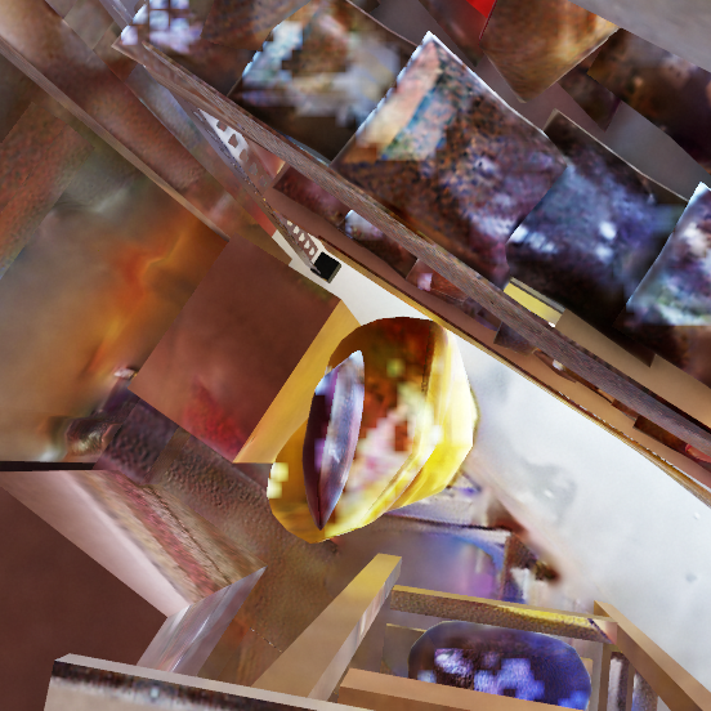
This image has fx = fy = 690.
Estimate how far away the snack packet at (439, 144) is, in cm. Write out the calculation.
Physical span ~ 12.0 cm
Opposite edges: (380, 100), (530, 212)
Span in the image = sqrt((530 - 380)**2 + (212 - 100)**2) = 187 px
Distance from the camera = focal length * physical span / span in the image = 690 * 12.0 / 187 = 44.3 cm
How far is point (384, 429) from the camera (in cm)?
79.2
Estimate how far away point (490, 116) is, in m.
0.43
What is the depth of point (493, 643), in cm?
85.6
